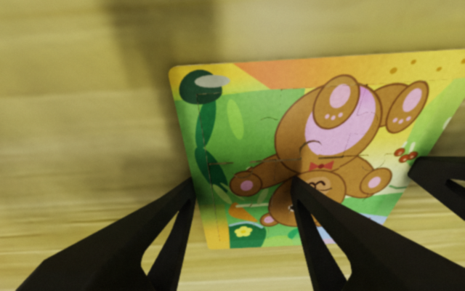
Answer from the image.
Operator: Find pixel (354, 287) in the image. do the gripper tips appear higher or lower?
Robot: Higher
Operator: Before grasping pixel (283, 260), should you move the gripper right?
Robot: Yes
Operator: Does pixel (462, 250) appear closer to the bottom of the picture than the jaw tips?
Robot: Yes
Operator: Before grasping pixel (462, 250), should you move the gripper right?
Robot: Yes
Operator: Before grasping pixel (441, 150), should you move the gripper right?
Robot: Yes
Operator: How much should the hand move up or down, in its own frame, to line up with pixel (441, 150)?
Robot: Up 2.4cm
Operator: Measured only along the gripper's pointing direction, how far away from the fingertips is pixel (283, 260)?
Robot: 0.8cm
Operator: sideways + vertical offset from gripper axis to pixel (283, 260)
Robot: Right 4.6cm and down 11.1cm
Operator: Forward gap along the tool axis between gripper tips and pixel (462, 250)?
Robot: 1.9cm
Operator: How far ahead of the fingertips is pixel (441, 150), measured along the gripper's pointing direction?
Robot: 1.0cm
